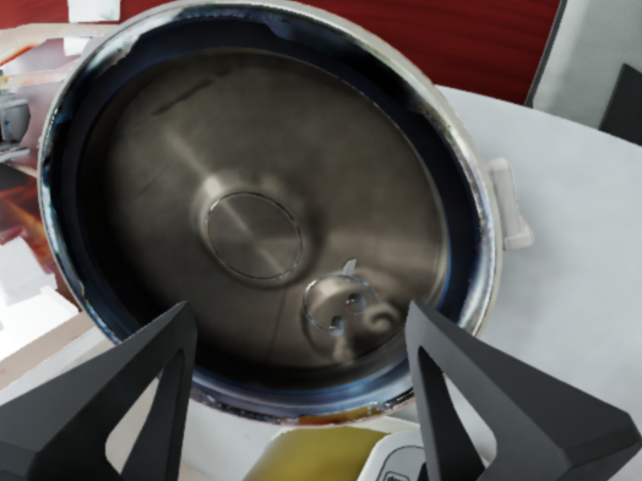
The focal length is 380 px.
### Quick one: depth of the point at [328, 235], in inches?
8.2 inches

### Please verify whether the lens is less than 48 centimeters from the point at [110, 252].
yes

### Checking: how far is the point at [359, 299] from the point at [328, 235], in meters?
0.042 meters

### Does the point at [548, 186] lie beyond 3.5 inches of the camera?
yes

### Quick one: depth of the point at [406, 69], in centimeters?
12.2 centimeters

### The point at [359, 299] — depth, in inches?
8.6 inches

